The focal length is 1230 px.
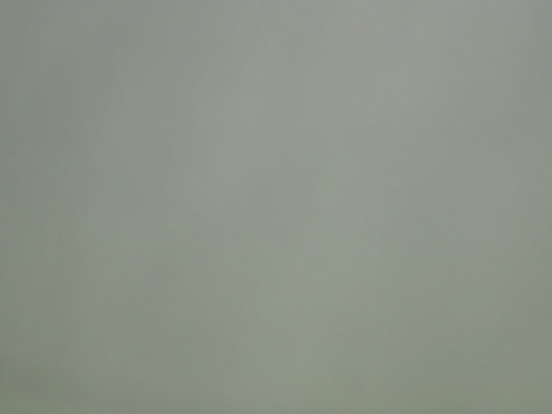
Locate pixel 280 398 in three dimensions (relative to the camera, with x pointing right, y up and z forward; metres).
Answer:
(0.000, -0.005, 0.031)

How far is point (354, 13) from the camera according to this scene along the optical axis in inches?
1.21

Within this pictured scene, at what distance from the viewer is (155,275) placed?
0.103 feet

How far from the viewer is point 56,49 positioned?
32 millimetres

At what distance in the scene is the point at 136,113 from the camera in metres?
0.03

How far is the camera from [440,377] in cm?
3.0

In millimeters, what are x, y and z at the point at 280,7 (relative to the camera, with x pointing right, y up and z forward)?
(0, 5, 31)

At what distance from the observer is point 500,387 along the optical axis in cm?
3.0

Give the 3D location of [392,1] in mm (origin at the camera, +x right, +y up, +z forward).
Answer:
(3, 5, 31)

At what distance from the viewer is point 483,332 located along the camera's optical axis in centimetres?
3.0

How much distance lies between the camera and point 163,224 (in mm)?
31

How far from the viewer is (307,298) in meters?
0.03
